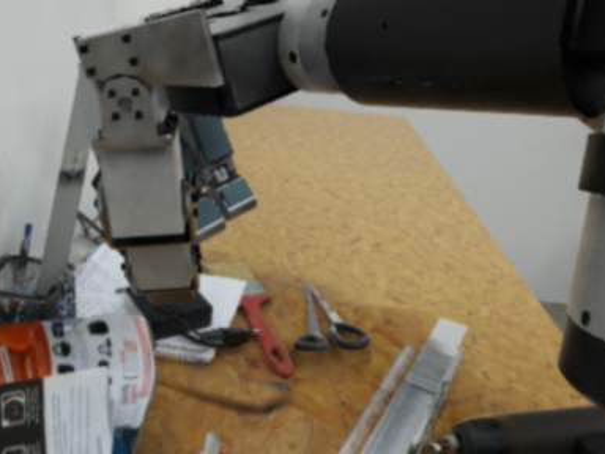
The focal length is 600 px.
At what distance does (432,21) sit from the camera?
190 millimetres

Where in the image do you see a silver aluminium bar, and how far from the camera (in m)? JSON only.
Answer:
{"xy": [393, 432], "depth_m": 0.516}

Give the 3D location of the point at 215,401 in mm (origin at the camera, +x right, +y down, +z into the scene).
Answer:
(-84, 167, 573)

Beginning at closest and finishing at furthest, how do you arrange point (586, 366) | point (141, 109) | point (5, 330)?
point (586, 366) < point (141, 109) < point (5, 330)

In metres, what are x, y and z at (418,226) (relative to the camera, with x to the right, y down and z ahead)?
(0.198, -0.001, 1.047)

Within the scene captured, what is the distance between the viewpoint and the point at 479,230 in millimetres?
1058

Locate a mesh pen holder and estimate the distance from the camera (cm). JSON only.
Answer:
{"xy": [19, 295], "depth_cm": 52.1}

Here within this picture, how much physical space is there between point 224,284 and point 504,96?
23.67 inches

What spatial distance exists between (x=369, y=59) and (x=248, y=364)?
47.3cm

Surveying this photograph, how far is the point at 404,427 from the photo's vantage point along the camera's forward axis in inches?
20.60

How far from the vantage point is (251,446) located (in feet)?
1.721

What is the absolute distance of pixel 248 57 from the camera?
9.57 inches

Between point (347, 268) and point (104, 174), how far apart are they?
0.639 meters

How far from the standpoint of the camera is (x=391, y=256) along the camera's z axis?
923 millimetres

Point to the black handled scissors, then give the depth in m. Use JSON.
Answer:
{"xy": [355, 346], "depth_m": 0.636}

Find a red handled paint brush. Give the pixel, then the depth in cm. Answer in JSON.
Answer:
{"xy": [254, 295], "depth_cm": 75.2}

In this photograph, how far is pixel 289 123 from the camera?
1.639m

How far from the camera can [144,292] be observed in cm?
31.1

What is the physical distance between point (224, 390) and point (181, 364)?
0.192 ft

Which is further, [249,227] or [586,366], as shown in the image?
[249,227]

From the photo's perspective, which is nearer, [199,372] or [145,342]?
[145,342]
